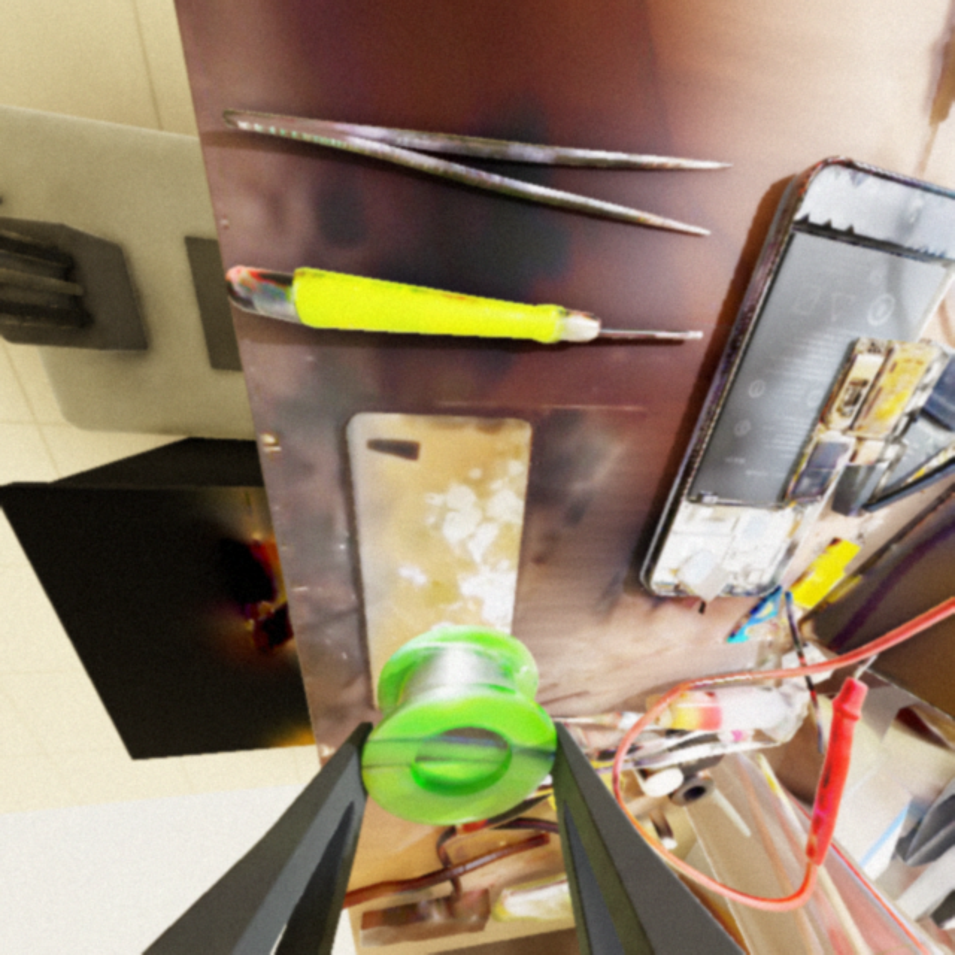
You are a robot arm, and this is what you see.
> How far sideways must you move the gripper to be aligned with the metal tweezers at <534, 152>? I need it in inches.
0.9 in to the right.
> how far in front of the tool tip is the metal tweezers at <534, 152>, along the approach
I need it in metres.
0.041 m.
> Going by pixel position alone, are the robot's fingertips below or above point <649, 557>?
Below.
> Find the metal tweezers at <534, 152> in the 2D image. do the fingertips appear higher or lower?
Lower.
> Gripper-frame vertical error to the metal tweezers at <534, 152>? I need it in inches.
6.6 in up.
